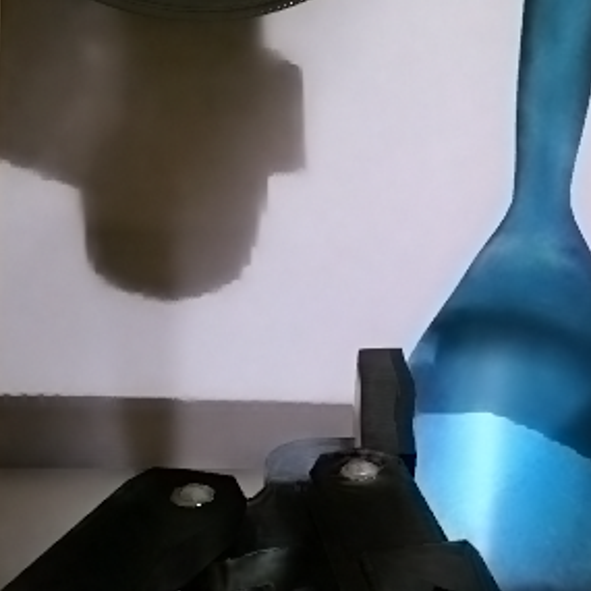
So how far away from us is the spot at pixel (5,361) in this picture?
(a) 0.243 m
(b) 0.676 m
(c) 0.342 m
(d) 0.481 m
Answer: (a) 0.243 m
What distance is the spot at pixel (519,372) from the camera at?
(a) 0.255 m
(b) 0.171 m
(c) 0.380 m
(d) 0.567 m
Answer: (b) 0.171 m
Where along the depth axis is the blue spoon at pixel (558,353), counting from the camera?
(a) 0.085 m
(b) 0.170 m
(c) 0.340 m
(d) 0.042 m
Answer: (b) 0.170 m
